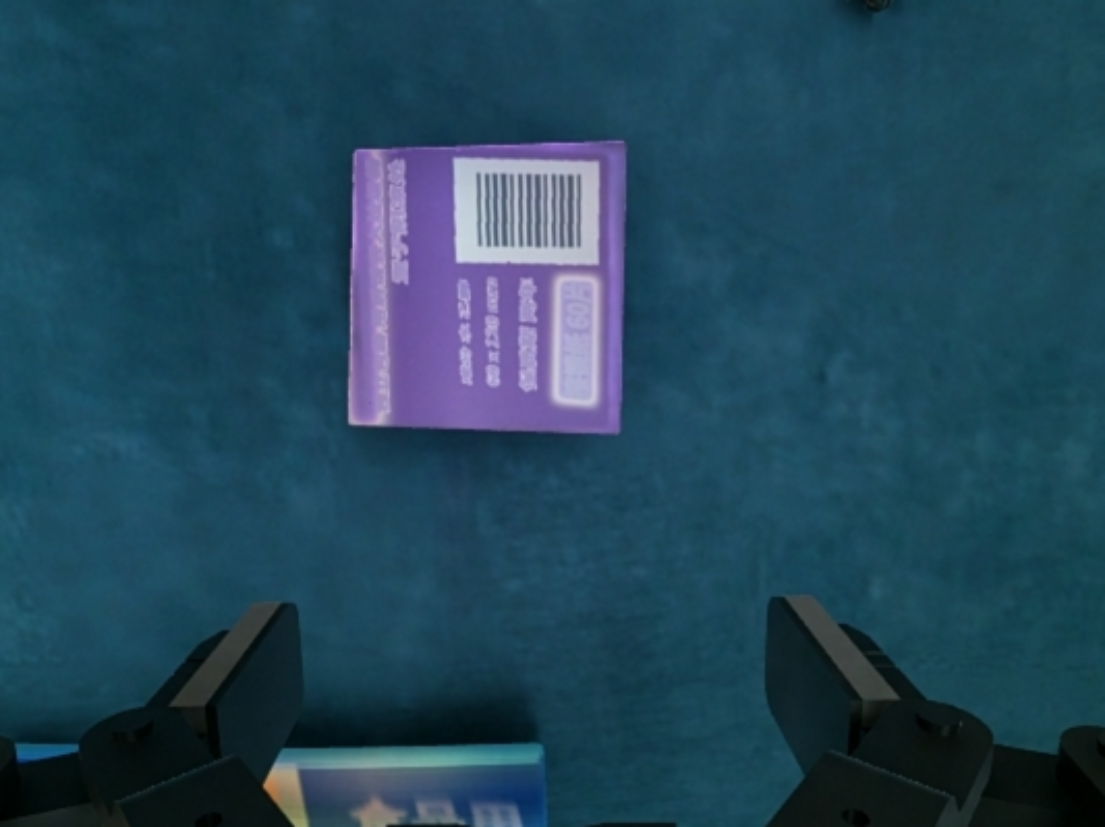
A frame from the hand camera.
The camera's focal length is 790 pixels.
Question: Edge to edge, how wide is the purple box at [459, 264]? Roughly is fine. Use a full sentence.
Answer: For the purple box at [459, 264], the width is 6 centimetres.

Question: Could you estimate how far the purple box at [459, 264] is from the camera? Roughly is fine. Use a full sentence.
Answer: The purple box at [459, 264] appears at a camera distance of 19 centimetres.

